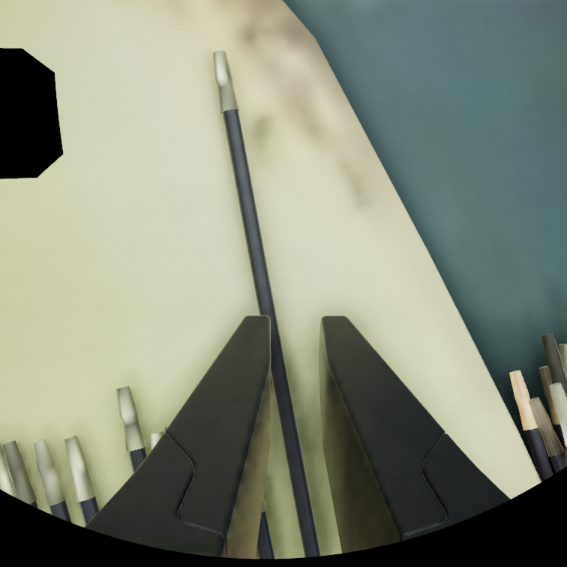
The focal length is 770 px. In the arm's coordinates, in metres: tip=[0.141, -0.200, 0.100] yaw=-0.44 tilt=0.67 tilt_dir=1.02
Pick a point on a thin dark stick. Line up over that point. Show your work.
Thin dark stick: at (264, 284)
Where the gripper would land: (291, 340)
Error right in the image ≈ -0.004 m
Error up in the image ≈ 0.009 m
Image right, in the arm's axes = (cos(yaw), sin(yaw)) = (cos(-0.44), sin(-0.44)) = (0.905, -0.426)
Image up, in the arm's axes = (-sin(yaw), cos(yaw)) = (0.426, 0.905)
Move = error right * image right + error up * image up = -0.004 * (0.905, -0.426) + 0.009 * (0.426, 0.905) = (0.000, 0.010) m
New position = tip + move = (0.141, -0.200) + (0.000, 0.010) = (0.141, -0.190) m
Length of the move = sqrt(0.000^2 + 0.010^2) = 0.010 m
Lined up before the move (within 0.02 m)? 0.010 < 0.02, so yes
